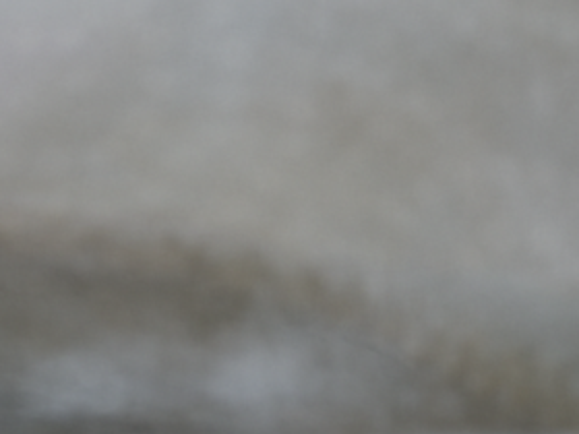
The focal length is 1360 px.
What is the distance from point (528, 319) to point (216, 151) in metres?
0.031

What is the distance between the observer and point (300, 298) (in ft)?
0.364

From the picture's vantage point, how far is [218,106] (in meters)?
0.105

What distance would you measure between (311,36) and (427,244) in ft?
0.066

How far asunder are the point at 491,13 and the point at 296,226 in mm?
23

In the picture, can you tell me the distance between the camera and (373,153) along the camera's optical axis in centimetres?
11.0

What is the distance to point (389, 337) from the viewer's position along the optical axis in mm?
114

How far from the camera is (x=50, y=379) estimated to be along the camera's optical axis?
11.3cm

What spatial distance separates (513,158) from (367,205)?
13mm

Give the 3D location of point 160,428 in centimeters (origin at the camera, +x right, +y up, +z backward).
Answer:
(-1.1, -1.9, -12.1)

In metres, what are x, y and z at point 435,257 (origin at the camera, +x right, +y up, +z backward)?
(0.012, -0.003, -0.113)

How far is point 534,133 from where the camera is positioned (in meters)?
0.113

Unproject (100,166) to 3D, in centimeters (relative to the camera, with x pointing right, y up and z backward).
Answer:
(-1.5, 0.4, -10.4)

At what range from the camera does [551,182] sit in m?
0.115

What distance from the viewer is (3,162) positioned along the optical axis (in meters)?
0.101

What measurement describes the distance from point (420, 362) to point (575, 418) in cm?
1.4

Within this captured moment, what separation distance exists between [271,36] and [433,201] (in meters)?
0.019

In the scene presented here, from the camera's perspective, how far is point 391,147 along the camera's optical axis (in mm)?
110
